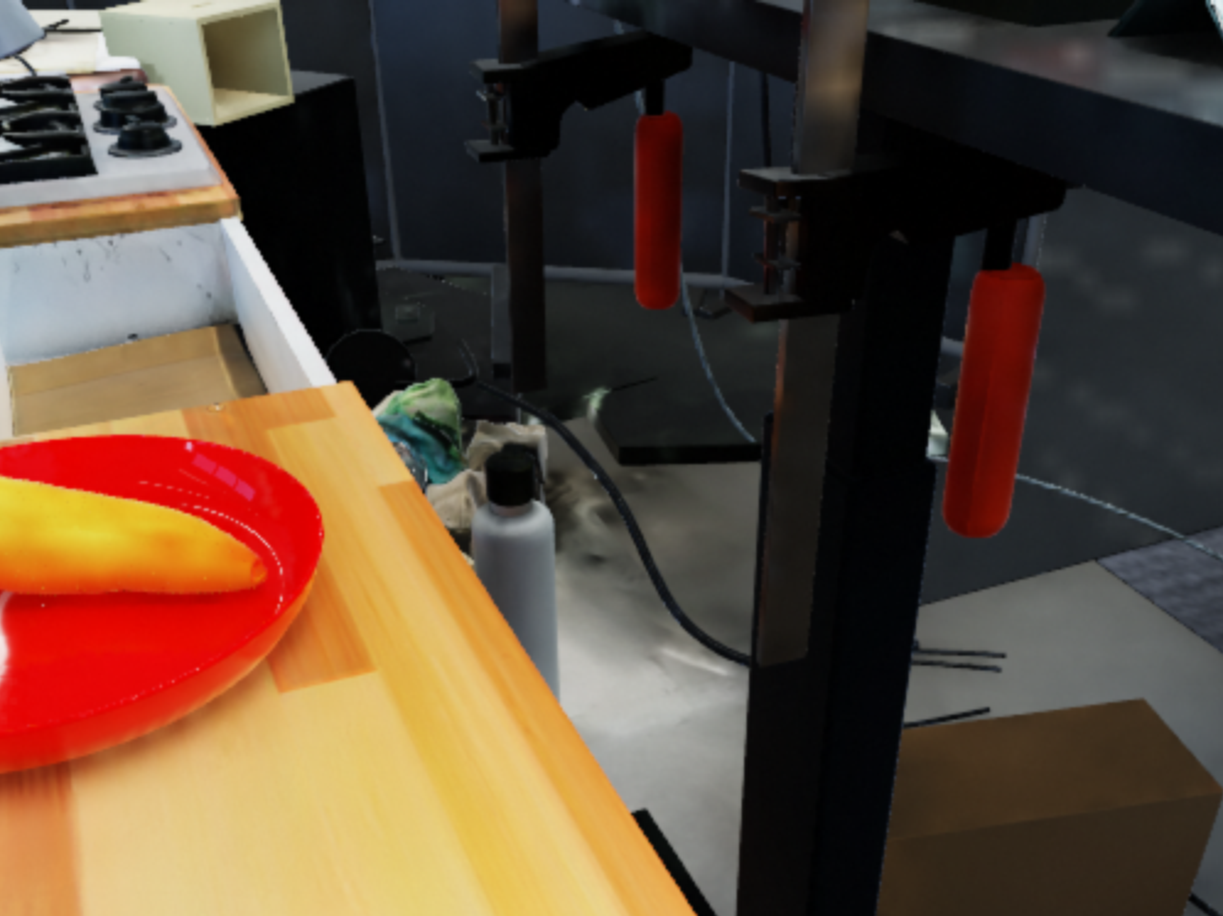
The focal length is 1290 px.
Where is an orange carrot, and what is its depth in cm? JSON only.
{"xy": [84, 531], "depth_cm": 40.7}
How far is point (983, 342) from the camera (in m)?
0.425
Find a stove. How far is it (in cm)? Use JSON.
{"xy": [13, 124], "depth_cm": 87.3}
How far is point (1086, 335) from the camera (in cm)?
205.5
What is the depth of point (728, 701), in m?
1.292
